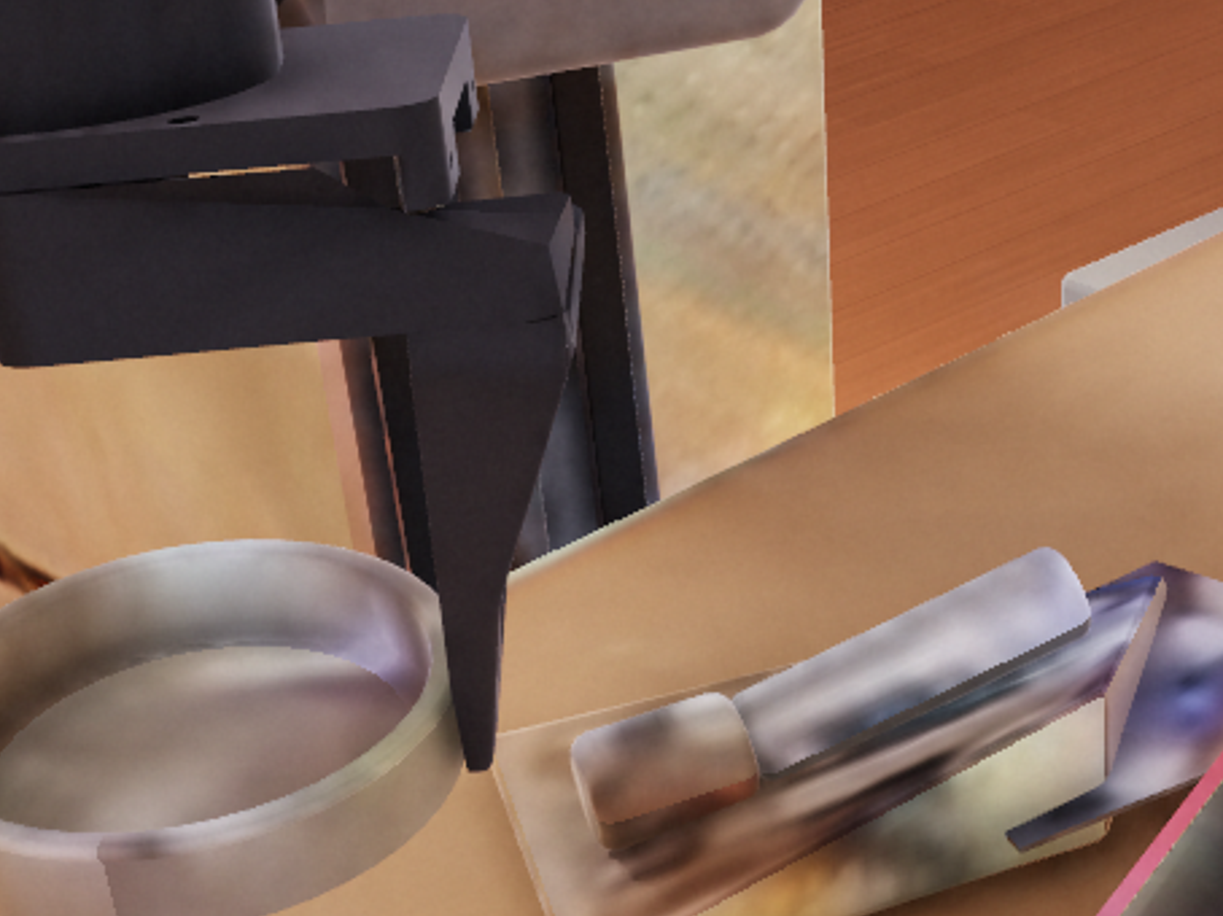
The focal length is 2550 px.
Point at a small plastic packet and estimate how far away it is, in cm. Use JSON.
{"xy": [720, 866], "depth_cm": 52.7}
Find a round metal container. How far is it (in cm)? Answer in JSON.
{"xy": [71, 798], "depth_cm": 37.2}
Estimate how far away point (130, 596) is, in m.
0.40
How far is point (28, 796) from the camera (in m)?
0.37
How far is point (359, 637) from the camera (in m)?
0.40
